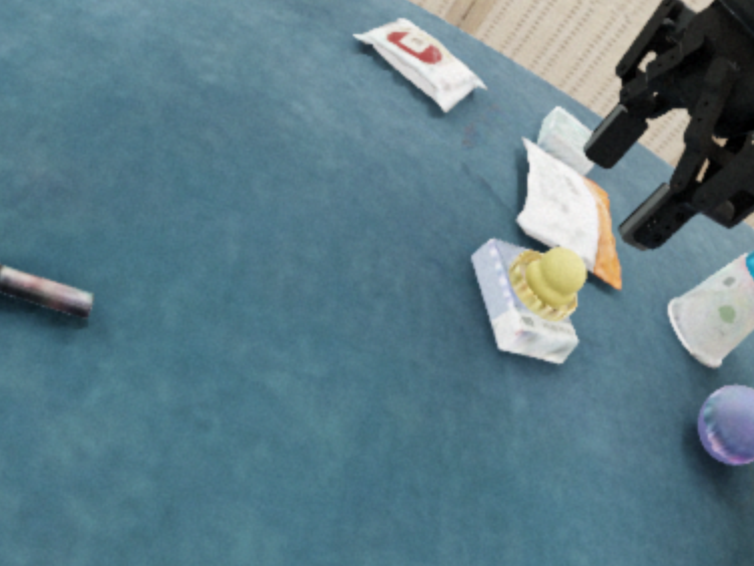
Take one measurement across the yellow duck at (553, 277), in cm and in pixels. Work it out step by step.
True size ≈ 3.4 cm
Edge pixels: (535, 296), (577, 255)
Size in the image = √((577 - 535)² + (296 - 255)²) = 59 px
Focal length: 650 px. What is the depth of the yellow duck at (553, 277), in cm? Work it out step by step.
Depth = focal length · true size / size in the image = 650 · 3.4 / 59 = 37.5 cm
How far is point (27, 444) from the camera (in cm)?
21.5
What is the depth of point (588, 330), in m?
0.428
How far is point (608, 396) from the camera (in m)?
0.393
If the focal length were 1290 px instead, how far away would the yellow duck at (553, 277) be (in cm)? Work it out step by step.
Depth = focal length · true size / size in the image = 1290 · 3.4 / 59 = 74.3 cm
